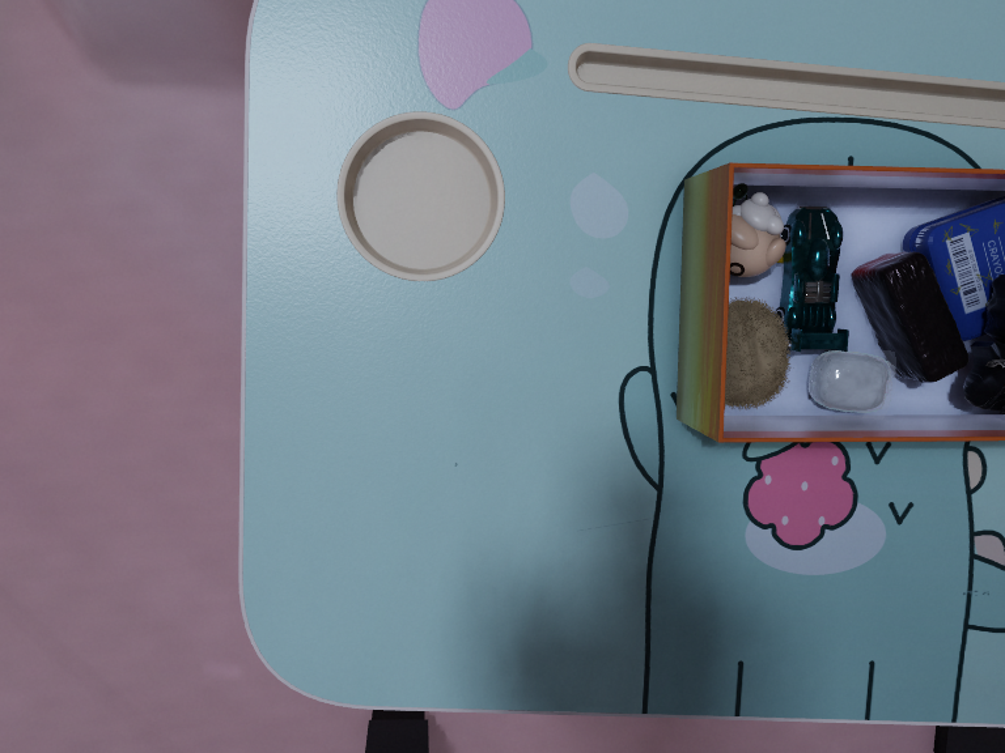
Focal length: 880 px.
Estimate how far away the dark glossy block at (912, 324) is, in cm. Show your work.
True span ≈ 6.9 cm
Opposite edges: (883, 255), (936, 380)
Span in the image = √((936 - 883)² + (380 - 255)²) = 136 px
Distance from the camera = focal length × true span / span in the image = 880 × 6.9 / 136 = 44.6 cm
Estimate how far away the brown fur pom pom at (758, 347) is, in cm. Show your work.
True span ≈ 5.3 cm
Opposite edges: (756, 410), (761, 302)
Span in the image = √((761 - 756)² + (410 - 302)²) = 108 px
Distance from the camera = focal length × true span / span in the image = 880 × 5.3 / 108 = 43.2 cm
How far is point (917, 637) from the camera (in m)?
0.49
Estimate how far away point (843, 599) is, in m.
0.49
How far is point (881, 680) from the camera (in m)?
0.49
